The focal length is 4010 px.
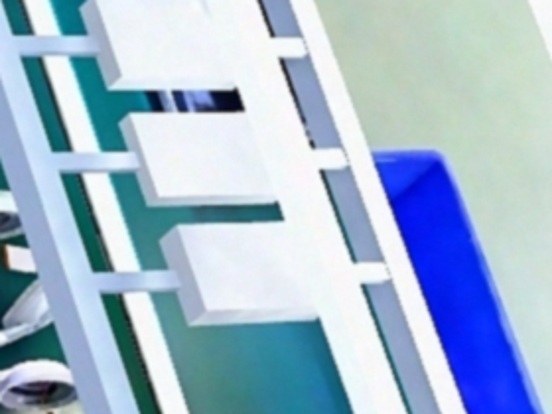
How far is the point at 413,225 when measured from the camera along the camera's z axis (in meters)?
5.611

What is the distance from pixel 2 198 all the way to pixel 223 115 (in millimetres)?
375

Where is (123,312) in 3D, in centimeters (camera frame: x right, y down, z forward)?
(-17.8, 12.3, 468.7)

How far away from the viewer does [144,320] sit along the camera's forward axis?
15.398 feet

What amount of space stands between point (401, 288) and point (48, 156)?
442 millimetres

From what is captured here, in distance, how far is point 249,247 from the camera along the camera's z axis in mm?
4191

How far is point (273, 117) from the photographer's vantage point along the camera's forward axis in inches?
149.56

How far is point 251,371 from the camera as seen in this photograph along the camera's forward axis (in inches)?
187.09

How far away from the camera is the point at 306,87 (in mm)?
4426

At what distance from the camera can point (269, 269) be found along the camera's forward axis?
4.192 metres

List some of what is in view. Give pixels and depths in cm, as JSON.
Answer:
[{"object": "white cat ear headphones", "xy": [54, 385], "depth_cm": 449.3}]

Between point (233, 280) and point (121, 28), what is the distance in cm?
30.6

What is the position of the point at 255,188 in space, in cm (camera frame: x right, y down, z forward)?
(-2.2, -2.0, 425.8)

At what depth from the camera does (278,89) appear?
150.47 inches

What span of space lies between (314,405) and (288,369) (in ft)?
0.171
